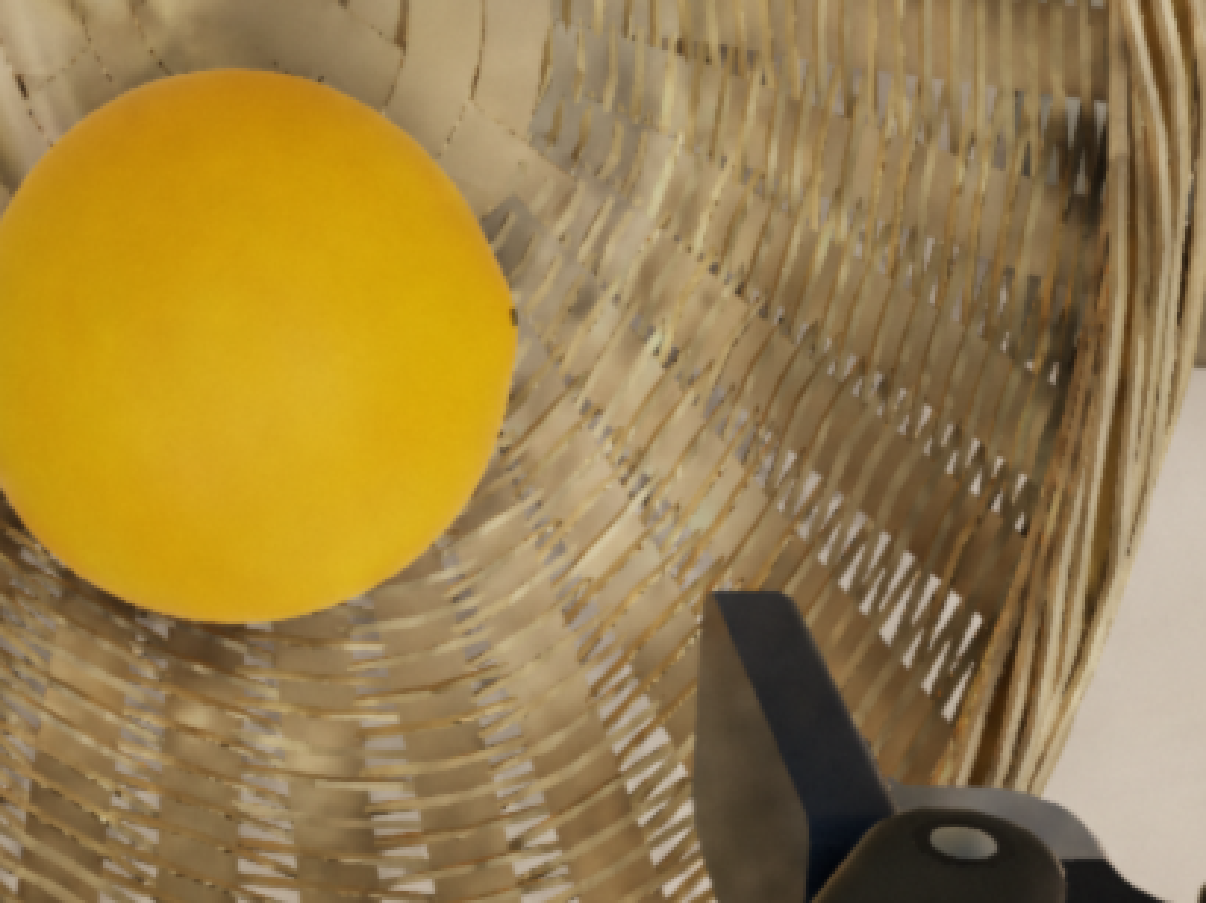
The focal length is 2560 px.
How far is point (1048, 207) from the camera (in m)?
0.252
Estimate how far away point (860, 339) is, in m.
0.271
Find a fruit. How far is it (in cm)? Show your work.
Location: (251, 342)
Edge pixels: (153, 611), (328, 85)
Size in pixels = sqrt((328 - 153)^2 + (611 - 85)^2) = 554 px
True size: about 5.6 cm
Distance from the camera = focal length * true size / size in pixels = 2560 * 5.6 / 554 = 25.9 cm
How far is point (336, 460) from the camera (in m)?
0.246
